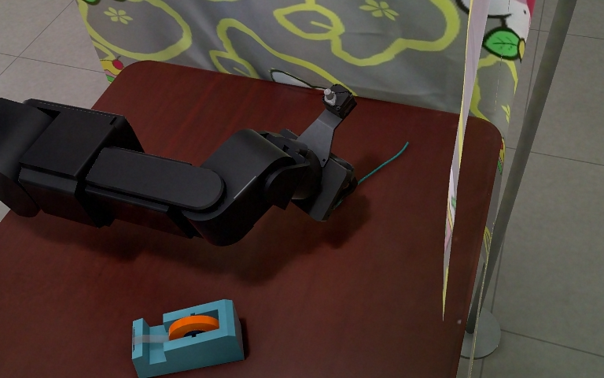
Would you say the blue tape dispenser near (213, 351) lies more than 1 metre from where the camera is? no
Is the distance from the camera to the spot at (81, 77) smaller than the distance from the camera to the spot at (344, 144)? no
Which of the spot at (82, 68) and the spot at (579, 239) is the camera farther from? the spot at (82, 68)
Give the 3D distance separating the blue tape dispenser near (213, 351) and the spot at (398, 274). 0.23 metres
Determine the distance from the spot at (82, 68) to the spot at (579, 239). 1.73 metres
